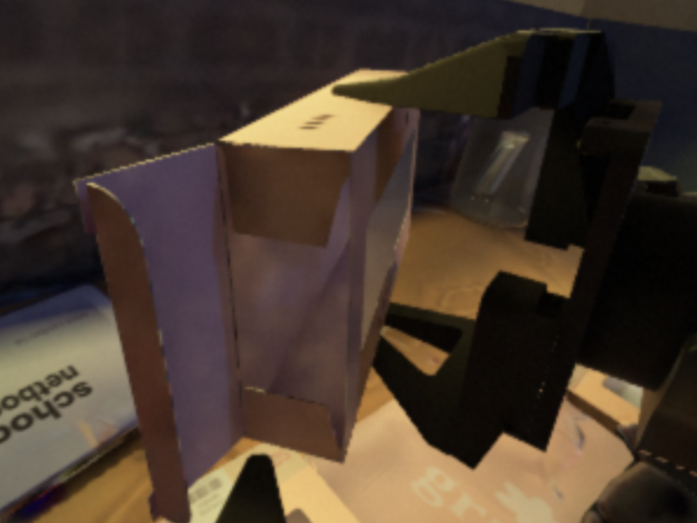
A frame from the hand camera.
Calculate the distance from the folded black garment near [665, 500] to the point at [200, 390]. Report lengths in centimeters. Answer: 44.4 cm.
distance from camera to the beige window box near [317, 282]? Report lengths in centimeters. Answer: 22.1 cm.
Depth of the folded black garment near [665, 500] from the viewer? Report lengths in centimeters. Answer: 42.0 cm.
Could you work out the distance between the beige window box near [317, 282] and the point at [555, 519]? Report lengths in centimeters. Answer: 35.6 cm.
